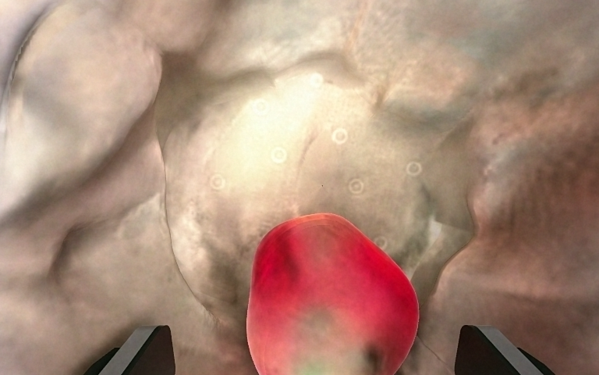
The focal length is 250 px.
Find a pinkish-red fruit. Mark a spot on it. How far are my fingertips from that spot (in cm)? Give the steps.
Where the fingertips would meet: at (313, 333), depth ≈ 8.0 cm
Pinkish-red fruit: at (339, 309), depth ≈ 9.3 cm
Forward = object depth - fingertip depth = 9.3 - 8.0 = 1.3 cm
Right of the fingertips ≈ 1.0 cm
Down from the fingertips ≈ -0.1 cm
Total distance = √(forward² + right² + down²) = √(1.3² + 1.0² + (-0.1)²) = 1.6 cm
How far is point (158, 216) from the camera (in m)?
0.104
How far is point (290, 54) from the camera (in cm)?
11.6
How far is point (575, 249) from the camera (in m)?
0.083
